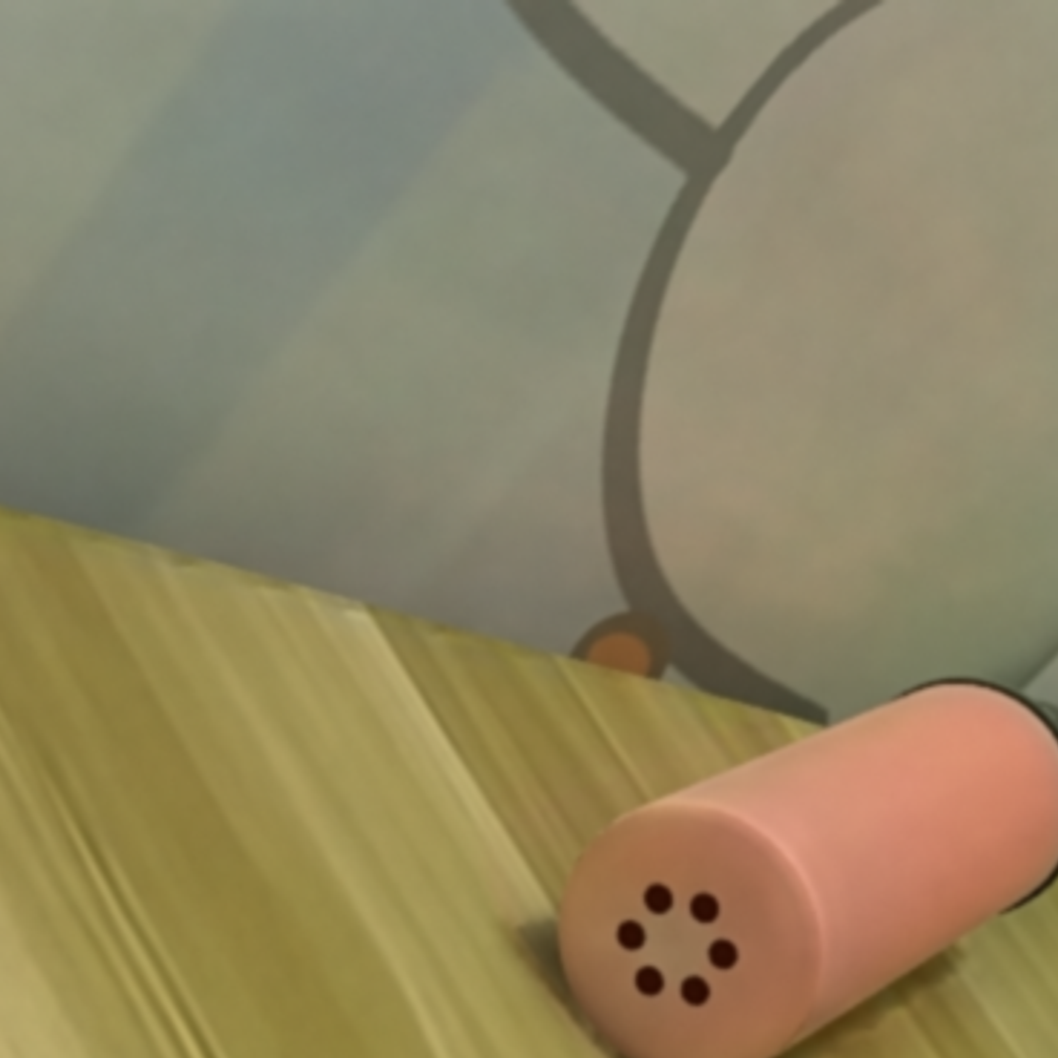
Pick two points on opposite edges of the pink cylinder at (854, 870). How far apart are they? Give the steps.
Actual span: about 4.6 cm
Endpoints: (791, 744), (905, 973)
Apparent span = sqrt((905 - 791)^2 + (973 - 744)^2) = 256 px
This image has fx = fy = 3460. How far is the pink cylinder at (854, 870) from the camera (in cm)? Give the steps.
Depth = focal length * actual span / apparent span = 3460 * 4.6 / 256 = 62.2 cm
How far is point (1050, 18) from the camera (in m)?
0.607
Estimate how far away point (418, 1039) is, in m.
0.559
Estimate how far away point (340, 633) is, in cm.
64.8
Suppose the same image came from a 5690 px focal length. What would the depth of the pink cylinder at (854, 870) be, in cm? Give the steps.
Depth = focal length * actual span / apparent span = 5690 * 4.6 / 256 = 102.2 cm
